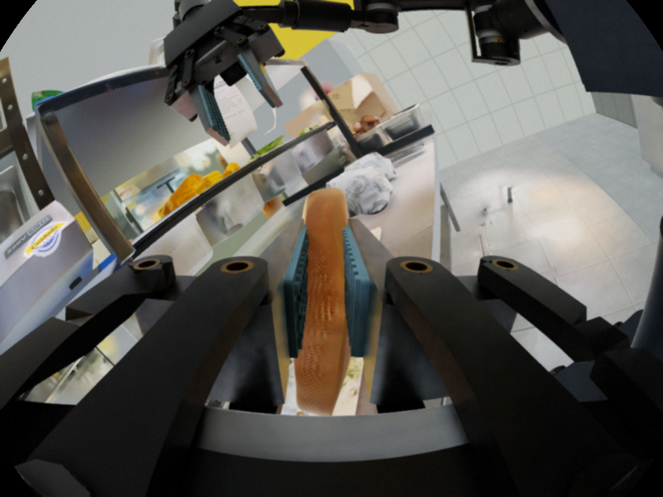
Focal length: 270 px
The distance between the camera and the steel pan at column 401, row 122 comes out to 0.835 m.
The camera's distance to the point at column 344, row 127 is greater than its distance to the point at column 237, row 331 by 0.859 m.
The point at column 303, row 358 is at a depth of 0.087 m.
Going straight from the point at column 237, row 331 to the steel pan at column 401, row 122 covers 0.957 m.
When the point at column 133, row 157 and the point at column 301, row 225 are compared by camera distance, the farther is the point at column 133, row 157.
Along the camera's viewing axis, the point at column 351, row 373 is 0.202 m out.
The point at column 309, row 134 sits 0.748 m from the camera.
